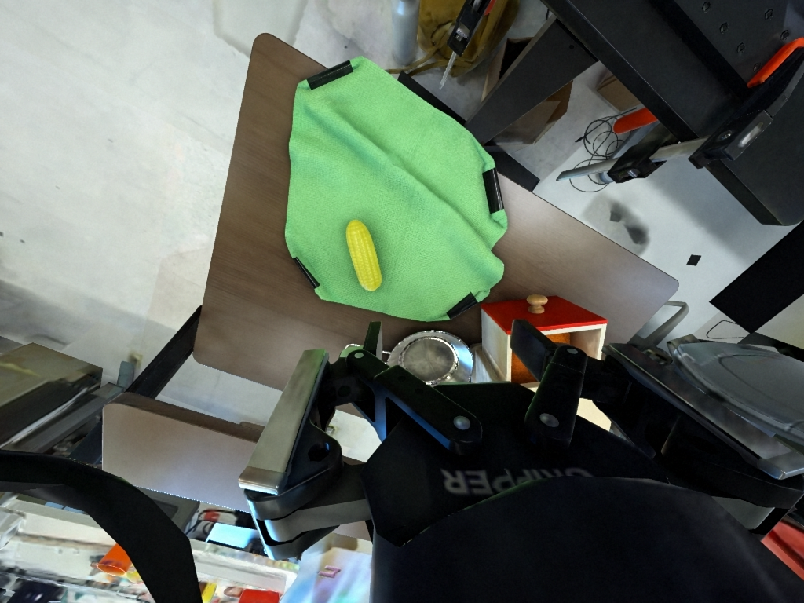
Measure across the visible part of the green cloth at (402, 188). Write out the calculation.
True size ≈ 26.0 cm
Opposite edges: (289, 184), (501, 193)
Apparent size = sqrt((501 - 289)^2 + (193 - 184)^2) = 212 px
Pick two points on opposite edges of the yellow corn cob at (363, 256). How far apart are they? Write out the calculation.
True size ≈ 9.1 cm
Opposite edges: (353, 219), (373, 290)
Apparent size = sqrt((373 - 353)^2 + (290 - 219)^2) = 74 px
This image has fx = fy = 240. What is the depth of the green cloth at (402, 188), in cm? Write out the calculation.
Distance from the camera = focal length * true size / apparent size = 240 * 26.0 / 212 = 29.4 cm
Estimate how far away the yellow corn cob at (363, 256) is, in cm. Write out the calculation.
Distance from the camera = focal length * true size / apparent size = 240 * 9.1 / 74 = 29.5 cm
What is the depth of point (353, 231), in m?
0.288
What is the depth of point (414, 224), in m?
0.312
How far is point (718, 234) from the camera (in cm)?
101.1
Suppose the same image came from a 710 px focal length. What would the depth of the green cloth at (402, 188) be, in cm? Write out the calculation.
Distance from the camera = focal length * true size / apparent size = 710 * 26.0 / 212 = 87.1 cm
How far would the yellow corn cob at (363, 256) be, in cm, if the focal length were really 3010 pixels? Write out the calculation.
Distance from the camera = focal length * true size / apparent size = 3010 * 9.1 / 74 = 370.1 cm
